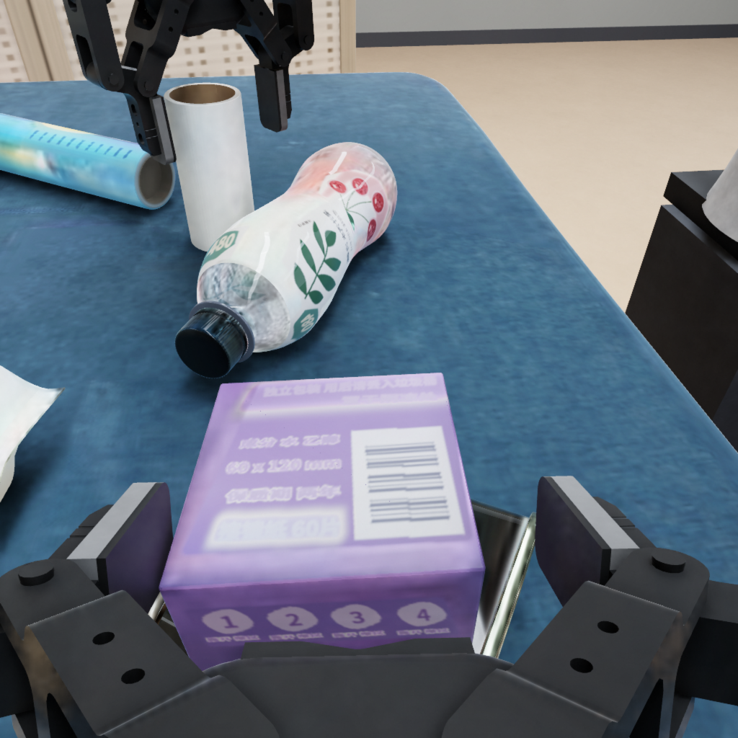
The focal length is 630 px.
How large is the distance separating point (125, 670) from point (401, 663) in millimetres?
33

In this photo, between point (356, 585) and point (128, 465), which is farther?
point (128, 465)

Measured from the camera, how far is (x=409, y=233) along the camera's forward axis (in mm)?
450

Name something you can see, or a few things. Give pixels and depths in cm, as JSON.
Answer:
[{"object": "blue cling film roll", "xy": [90, 163], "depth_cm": 45.6}, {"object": "plastic bottle", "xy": [285, 277], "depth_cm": 30.4}]

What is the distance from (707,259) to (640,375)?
17.1cm

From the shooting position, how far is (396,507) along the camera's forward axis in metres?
0.147

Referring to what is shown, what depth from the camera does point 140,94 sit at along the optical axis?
1.094 feet

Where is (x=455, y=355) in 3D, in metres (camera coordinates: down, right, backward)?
(-0.007, 0.048, -0.343)

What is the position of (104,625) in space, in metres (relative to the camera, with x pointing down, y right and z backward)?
(0.032, -0.033, -0.078)

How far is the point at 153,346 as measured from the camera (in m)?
0.346

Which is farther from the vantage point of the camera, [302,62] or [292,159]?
[302,62]

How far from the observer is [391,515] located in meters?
0.145

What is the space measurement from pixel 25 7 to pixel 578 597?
113.0cm

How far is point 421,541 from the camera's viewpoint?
0.456ft

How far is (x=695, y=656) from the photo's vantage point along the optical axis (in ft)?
0.319

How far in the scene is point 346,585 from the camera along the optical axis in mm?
135

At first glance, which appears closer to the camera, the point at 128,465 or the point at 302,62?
the point at 128,465

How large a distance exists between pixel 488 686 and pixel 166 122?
0.356 m
